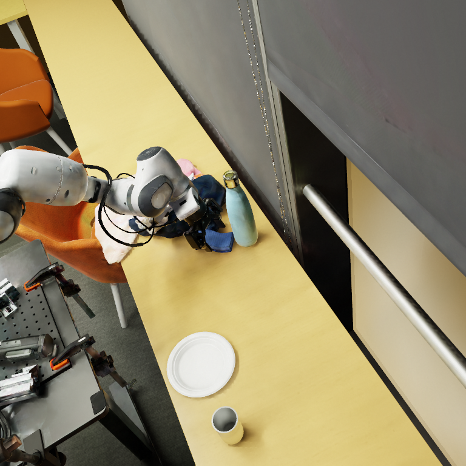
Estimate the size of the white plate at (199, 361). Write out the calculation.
Physical size ~ 17.3 cm
Opposite edges: (167, 364), (234, 364)
Size in pixels = 234 - 167 = 67 px
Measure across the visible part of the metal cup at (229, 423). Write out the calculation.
Physical size ~ 5.4 cm
Opposite edges: (216, 431), (239, 419)
Size in pixels = sqrt((239 - 216)**2 + (431 - 419)**2) = 26 px
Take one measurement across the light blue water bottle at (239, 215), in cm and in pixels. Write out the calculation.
Physical size ~ 6.9 cm
Opposite edges: (228, 219), (252, 212)
Size in pixels = sqrt((252 - 228)**2 + (219 - 212)**2) = 25 px
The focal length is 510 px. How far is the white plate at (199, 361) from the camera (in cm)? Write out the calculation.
Distance = focal length * physical size / size in pixels = 510 * 17.3 / 67 = 131.7 cm
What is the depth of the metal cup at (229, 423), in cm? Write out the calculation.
Distance = focal length * physical size / size in pixels = 510 * 5.4 / 26 = 105.9 cm
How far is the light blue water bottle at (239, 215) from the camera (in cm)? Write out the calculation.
Distance = focal length * physical size / size in pixels = 510 * 6.9 / 25 = 140.8 cm
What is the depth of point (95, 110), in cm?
213.1
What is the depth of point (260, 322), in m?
1.31
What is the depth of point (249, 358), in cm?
125.3
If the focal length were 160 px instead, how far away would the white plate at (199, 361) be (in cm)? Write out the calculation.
Distance = focal length * physical size / size in pixels = 160 * 17.3 / 67 = 41.3 cm
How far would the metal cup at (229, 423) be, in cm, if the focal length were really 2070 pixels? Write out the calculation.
Distance = focal length * physical size / size in pixels = 2070 * 5.4 / 26 = 429.9 cm
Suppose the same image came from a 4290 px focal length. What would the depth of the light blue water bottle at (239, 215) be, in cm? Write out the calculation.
Distance = focal length * physical size / size in pixels = 4290 * 6.9 / 25 = 1184.0 cm
